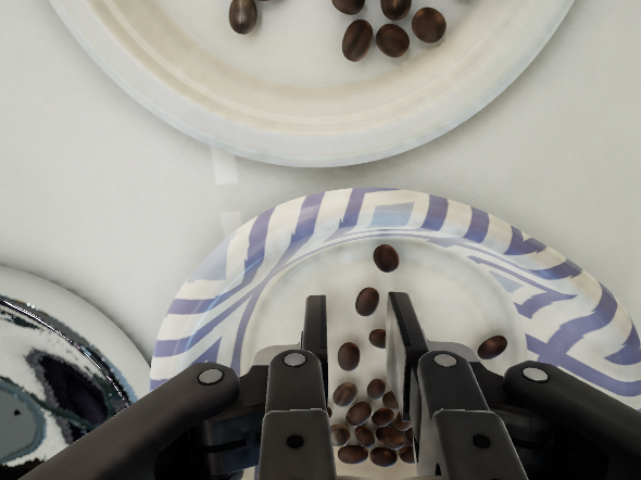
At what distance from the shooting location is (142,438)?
0.078m

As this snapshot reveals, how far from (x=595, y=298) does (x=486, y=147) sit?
0.056m

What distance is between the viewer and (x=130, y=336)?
167mm

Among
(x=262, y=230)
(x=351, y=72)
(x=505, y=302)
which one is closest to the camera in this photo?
(x=262, y=230)

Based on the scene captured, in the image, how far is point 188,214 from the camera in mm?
152

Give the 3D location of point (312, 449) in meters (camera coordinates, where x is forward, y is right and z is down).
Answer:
(0.070, -0.001, 0.033)

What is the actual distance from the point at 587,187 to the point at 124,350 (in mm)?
171

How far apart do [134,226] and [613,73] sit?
16.2cm

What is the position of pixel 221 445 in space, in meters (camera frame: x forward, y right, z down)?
(0.094, -0.021, 0.043)

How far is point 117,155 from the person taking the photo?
0.478 feet

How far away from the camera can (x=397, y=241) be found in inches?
5.91

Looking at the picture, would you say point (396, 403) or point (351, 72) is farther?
point (396, 403)

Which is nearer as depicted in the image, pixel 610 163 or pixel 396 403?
pixel 610 163

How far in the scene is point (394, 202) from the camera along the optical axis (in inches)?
4.40

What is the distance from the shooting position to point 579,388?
9.0 centimetres

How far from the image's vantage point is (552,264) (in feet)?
0.383
